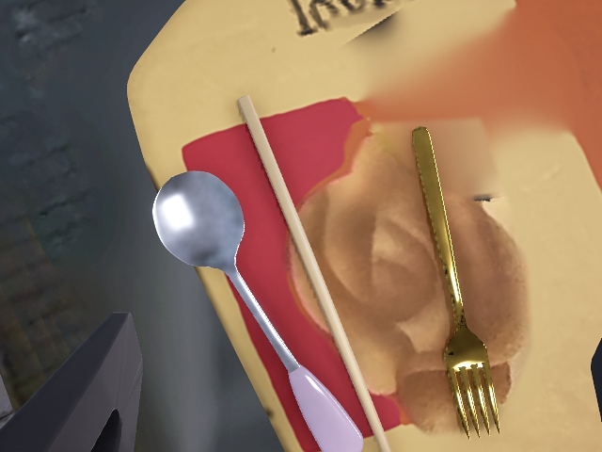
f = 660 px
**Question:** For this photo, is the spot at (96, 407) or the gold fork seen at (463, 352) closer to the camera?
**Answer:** The spot at (96, 407)

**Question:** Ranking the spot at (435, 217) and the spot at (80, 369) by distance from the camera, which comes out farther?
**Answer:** The spot at (435, 217)

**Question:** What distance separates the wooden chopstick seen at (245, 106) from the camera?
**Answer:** Around 31.6 cm

